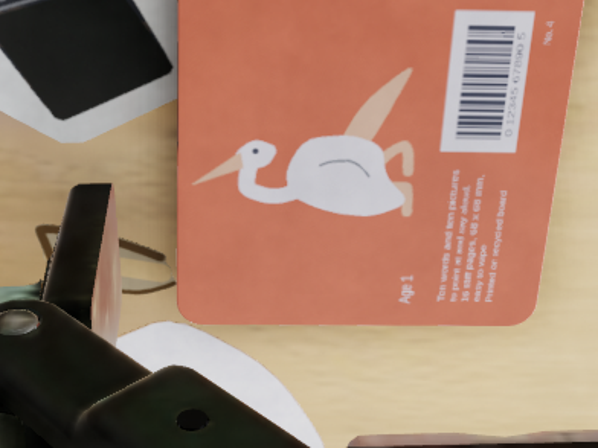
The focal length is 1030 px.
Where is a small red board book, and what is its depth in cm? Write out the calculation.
Pixel: (365, 209)
Opposite edges: (177, 126), (562, 132)
Apparent size = √((562 − 177)² + (132 − 126)²) = 385 px
True size ≈ 6.8 cm
Depth = focal length × true size ÷ apparent size = 1030 × 6.8 ÷ 385 = 18.2 cm
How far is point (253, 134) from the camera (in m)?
0.181
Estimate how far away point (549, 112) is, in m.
0.182
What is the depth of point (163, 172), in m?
0.201
